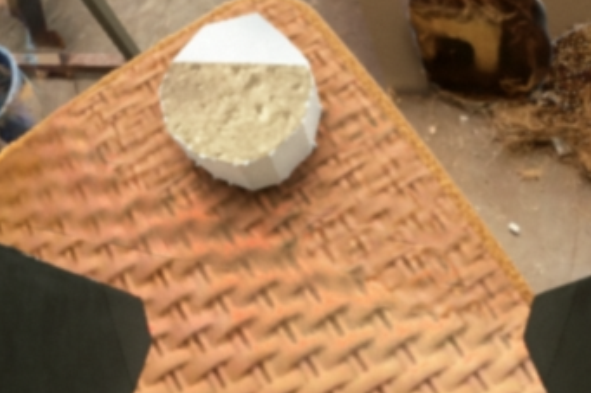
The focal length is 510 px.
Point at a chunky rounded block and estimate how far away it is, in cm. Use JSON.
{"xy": [233, 128], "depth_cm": 20.2}
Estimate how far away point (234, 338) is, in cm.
20.8
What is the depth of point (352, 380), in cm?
19.8
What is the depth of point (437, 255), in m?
0.209
